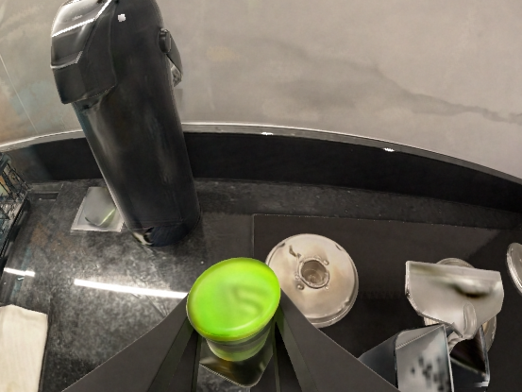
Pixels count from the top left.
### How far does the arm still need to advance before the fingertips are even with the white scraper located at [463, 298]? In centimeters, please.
4.4cm

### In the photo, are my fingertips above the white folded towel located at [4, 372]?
yes

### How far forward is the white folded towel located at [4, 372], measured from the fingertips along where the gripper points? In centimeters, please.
1.6cm

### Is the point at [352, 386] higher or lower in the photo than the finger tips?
lower

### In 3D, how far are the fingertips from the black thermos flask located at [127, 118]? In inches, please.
7.1in

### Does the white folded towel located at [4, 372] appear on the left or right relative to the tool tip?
left

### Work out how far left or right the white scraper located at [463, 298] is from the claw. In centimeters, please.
right by 21.4cm

